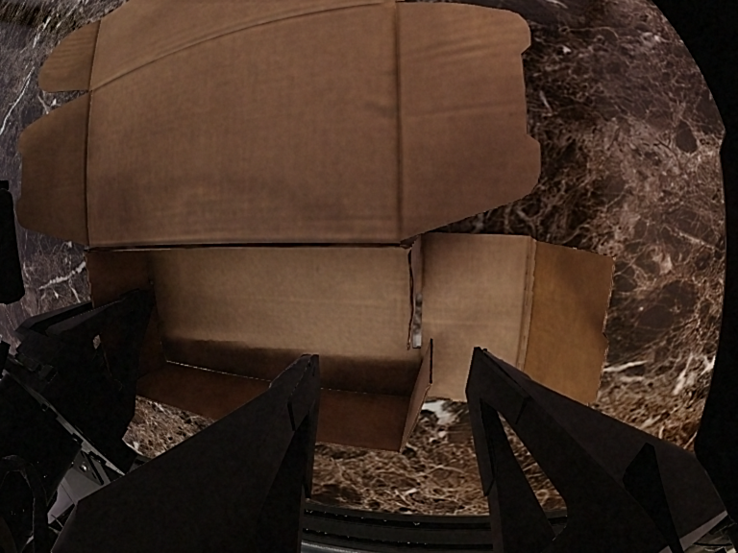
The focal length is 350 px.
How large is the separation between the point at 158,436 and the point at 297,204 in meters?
0.275

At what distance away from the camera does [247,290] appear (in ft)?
0.630

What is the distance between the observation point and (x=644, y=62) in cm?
11.8

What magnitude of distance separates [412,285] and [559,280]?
66 millimetres

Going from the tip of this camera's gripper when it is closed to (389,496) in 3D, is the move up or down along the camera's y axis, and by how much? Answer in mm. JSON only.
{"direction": "down", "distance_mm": 126}

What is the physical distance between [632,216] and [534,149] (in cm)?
10.4

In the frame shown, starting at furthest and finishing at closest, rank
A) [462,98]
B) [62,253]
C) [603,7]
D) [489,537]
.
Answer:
[62,253] > [489,537] > [603,7] > [462,98]

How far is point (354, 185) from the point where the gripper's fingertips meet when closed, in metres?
0.062

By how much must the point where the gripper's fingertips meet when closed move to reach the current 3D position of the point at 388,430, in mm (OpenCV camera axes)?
(2, 46, 56)

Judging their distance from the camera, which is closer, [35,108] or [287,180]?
[287,180]

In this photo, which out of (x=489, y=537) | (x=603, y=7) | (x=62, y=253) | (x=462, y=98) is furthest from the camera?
(x=62, y=253)

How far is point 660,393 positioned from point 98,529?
24.7 centimetres

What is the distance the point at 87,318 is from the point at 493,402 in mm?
181

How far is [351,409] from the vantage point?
0.174 m

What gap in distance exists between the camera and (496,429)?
0.275ft

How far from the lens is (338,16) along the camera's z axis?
10.6 centimetres

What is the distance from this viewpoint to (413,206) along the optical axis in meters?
0.112

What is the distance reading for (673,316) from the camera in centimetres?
14.3

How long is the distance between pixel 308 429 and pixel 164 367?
17.8cm

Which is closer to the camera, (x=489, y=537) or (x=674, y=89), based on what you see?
(x=674, y=89)

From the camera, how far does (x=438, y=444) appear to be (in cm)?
19.3

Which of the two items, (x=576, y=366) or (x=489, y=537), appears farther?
(x=489, y=537)

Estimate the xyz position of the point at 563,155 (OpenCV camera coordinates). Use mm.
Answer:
(92, -57, 142)

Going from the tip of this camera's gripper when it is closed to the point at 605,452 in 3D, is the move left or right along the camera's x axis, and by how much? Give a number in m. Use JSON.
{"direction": "right", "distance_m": 0.027}

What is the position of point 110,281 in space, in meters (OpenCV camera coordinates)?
(-0.153, 0.003, 0.170)

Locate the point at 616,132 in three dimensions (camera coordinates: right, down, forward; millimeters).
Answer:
(120, -70, 132)

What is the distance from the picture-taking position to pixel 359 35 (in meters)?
0.106
